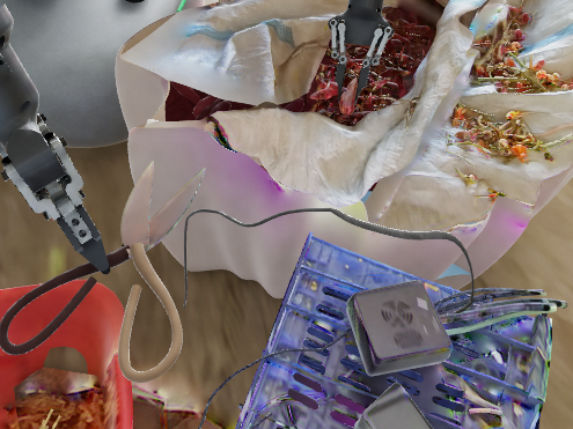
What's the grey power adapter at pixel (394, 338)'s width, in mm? 85
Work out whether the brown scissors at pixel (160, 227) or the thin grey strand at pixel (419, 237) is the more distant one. thin grey strand
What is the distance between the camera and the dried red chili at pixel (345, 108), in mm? 904
